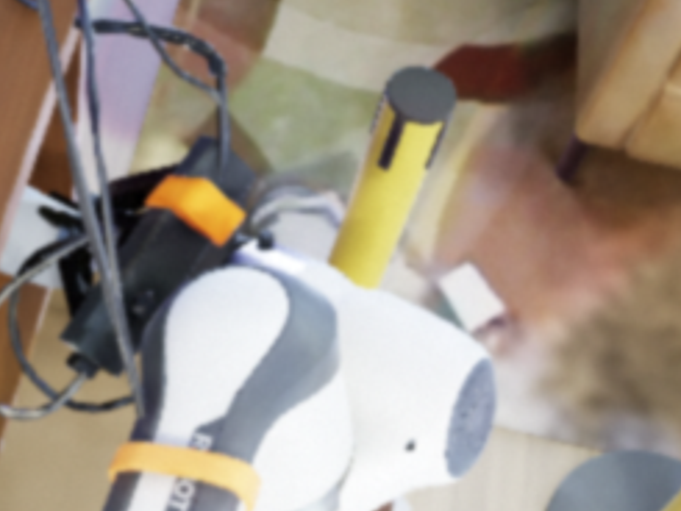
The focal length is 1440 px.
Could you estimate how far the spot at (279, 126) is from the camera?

8.7 feet

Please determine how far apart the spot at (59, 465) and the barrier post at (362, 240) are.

1.8 feet

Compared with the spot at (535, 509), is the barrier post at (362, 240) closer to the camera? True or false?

True

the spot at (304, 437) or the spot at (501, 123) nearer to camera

The spot at (304, 437)

